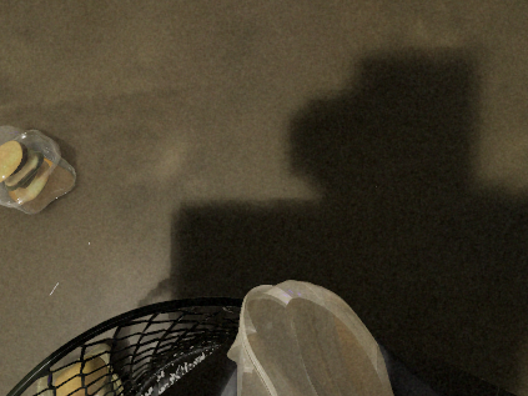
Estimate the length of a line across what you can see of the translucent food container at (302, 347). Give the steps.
Physical size ≈ 3.1 cm
Opposite edges: (237, 394), (387, 377)
Size in the image = √((387 − 237)² + (394 − 377)²) = 151 px
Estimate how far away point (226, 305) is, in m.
0.150
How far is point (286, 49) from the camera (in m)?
0.265
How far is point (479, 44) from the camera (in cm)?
26.5
